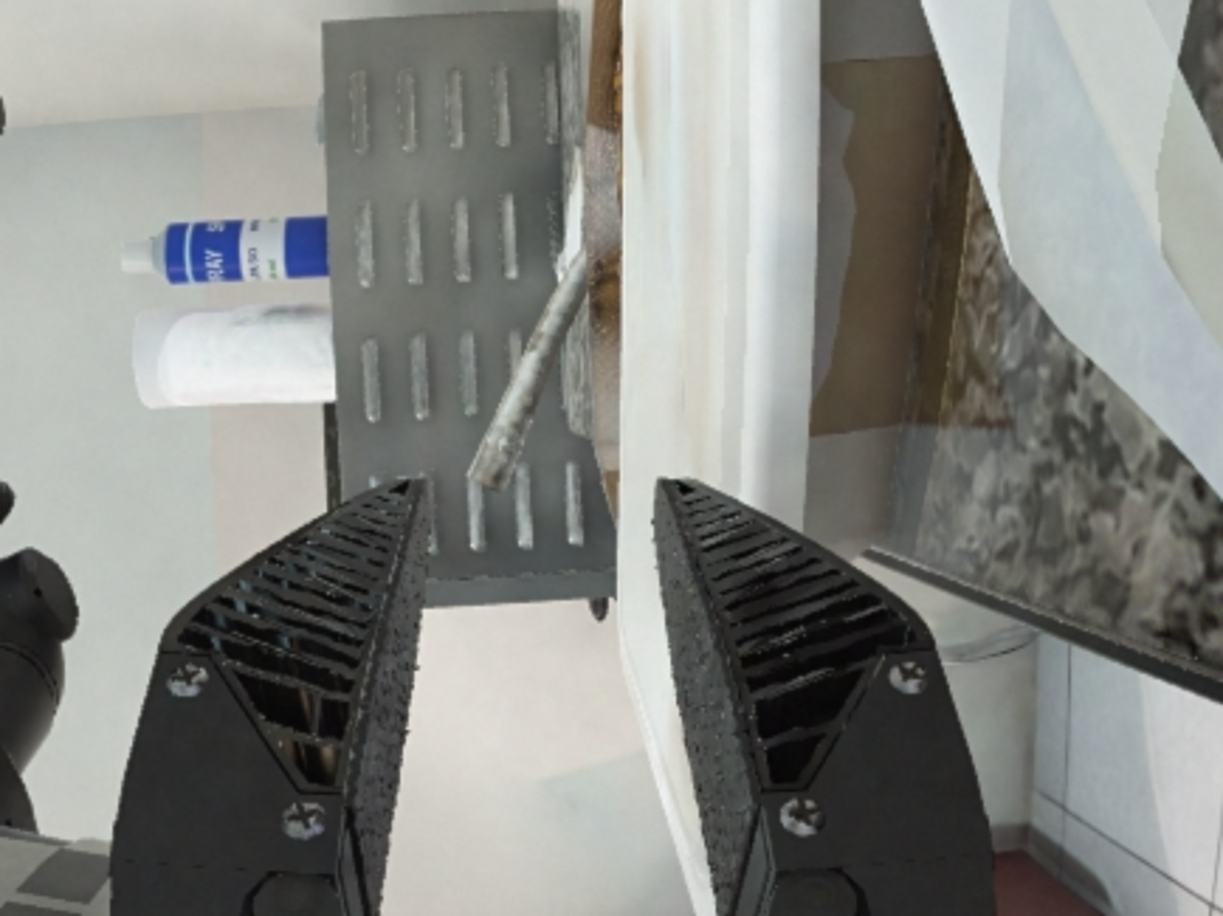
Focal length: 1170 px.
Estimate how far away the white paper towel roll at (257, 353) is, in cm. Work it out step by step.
Actual size ≈ 20.7 cm
Opposite edges: (132, 359), (332, 350)
Size in pixels = sqrt((332 - 132)^2 + (359 - 350)^2) = 200 px
Depth = focal length * actual size / size in pixels = 1170 * 20.7 / 200 = 121.1 cm
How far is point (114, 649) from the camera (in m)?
1.766
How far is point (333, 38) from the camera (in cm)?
114.8
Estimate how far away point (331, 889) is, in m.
0.102
